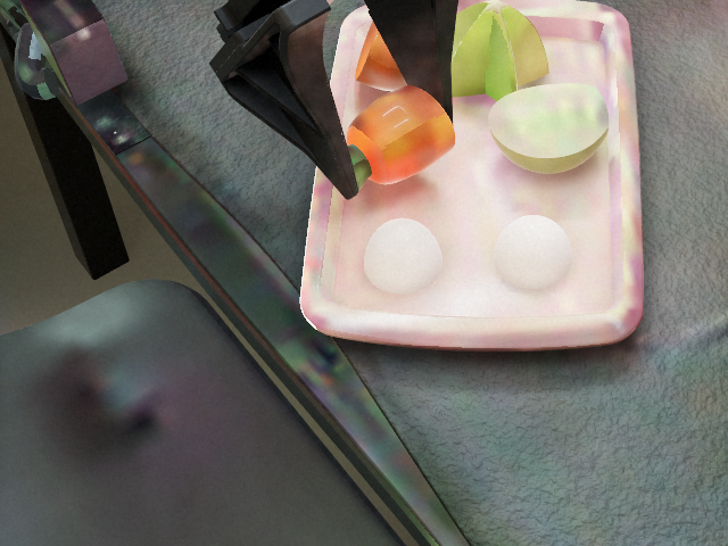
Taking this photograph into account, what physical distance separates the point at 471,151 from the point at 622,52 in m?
0.096

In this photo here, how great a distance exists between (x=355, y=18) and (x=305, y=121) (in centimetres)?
14.2

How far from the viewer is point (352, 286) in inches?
24.47

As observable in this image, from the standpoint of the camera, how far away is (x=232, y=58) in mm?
584

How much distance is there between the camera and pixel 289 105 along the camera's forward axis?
0.599 m

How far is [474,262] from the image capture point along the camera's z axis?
62.5 centimetres

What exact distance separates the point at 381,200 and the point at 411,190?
0.050 feet

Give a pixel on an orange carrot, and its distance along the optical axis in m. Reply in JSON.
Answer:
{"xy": [387, 139], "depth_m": 0.612}

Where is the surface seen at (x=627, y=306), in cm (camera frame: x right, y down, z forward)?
(11.3, 1.4, 59.0)

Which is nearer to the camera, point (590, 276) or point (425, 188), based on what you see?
point (590, 276)

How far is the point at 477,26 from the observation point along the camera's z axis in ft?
2.179

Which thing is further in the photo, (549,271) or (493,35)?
(493,35)

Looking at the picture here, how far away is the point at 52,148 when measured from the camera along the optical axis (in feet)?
4.765

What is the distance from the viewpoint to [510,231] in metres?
0.612

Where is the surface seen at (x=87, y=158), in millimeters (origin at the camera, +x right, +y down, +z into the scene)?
(-301, -124, 1491)

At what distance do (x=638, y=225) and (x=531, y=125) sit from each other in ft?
0.230

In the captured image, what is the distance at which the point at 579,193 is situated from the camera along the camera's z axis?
2.122 feet

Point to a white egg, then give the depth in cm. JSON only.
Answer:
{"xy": [529, 242], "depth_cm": 60.4}
